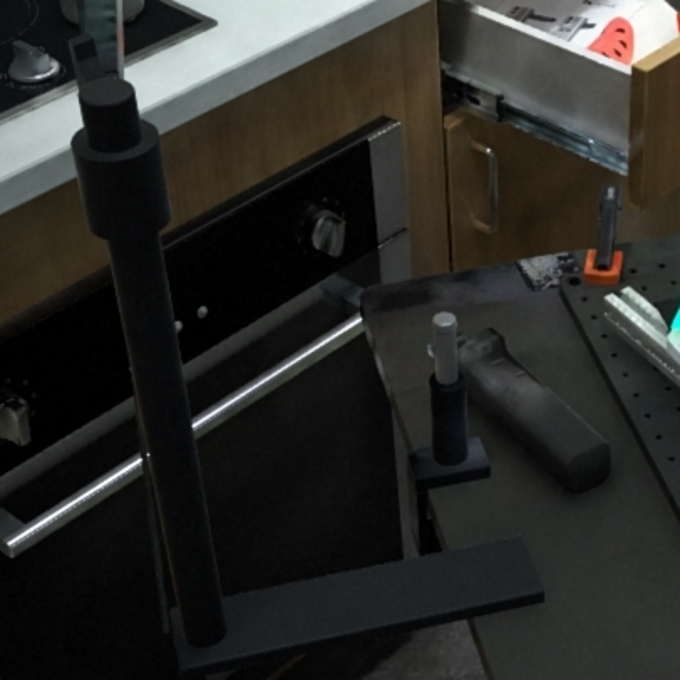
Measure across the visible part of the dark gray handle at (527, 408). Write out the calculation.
Actual size ≈ 4.6 cm
Opposite edges: (504, 432), (548, 388)
Apparent size = sqrt((548 - 504)^2 + (432 - 388)^2) = 62 px
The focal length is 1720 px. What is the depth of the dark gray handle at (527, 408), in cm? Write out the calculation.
Distance from the camera = focal length * actual size / apparent size = 1720 * 4.6 / 62 = 127.6 cm
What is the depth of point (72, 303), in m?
1.45
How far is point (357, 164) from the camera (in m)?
1.66
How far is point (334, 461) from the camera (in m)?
1.82
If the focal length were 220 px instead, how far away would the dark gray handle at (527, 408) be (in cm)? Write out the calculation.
Distance from the camera = focal length * actual size / apparent size = 220 * 4.6 / 62 = 16.3 cm
